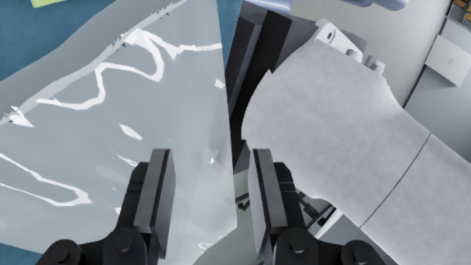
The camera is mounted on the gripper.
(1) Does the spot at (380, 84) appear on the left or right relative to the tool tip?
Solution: Right.
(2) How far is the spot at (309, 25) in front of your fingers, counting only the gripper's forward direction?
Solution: 16.1 cm.
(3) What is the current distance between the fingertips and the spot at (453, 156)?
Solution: 20.1 cm.
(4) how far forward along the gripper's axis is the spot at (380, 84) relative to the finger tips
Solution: 11.0 cm.
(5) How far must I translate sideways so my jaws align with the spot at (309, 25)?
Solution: Right by 8.5 cm.
